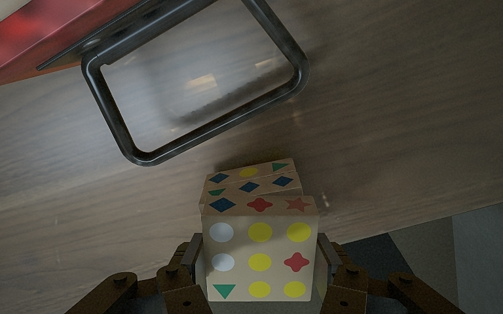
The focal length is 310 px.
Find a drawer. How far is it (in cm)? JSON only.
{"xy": [45, 48], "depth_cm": 9.8}
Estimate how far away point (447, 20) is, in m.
0.168
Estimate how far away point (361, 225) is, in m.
0.224
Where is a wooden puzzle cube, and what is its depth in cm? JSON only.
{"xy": [266, 207], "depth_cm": 15.0}
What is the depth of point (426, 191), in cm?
21.2
